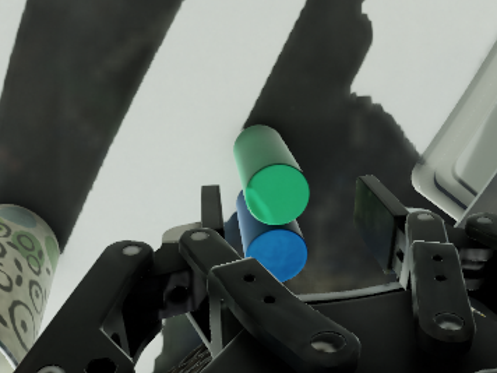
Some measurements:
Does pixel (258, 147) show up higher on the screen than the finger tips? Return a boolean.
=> true
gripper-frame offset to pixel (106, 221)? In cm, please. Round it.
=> 9 left, then 5 down, then 8 forward
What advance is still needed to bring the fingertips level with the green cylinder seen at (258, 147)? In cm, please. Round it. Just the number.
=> 4
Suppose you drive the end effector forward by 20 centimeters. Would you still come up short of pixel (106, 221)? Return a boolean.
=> false
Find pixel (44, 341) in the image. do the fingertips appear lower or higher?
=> higher
